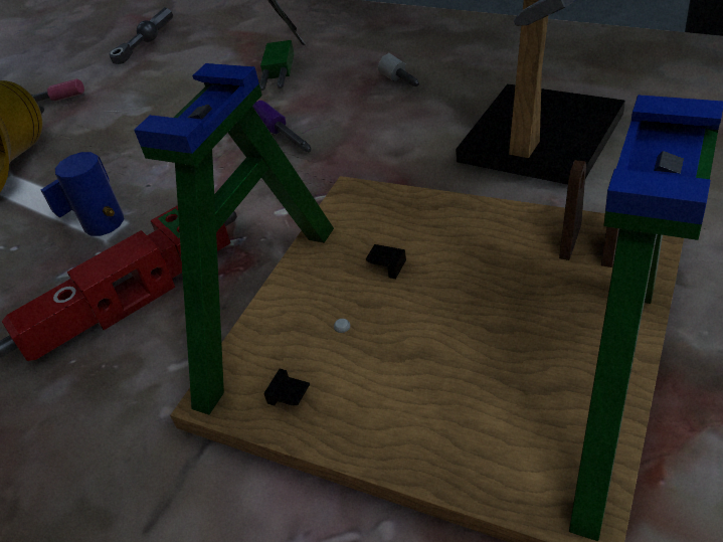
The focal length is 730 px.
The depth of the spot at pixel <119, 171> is 504 millimetres.
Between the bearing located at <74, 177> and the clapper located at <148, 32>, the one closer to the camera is the bearing.
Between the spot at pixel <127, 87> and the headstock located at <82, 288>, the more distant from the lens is the spot at pixel <127, 87>.
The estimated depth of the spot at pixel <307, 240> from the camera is 401 millimetres.
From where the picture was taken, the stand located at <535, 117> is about 420 millimetres away.
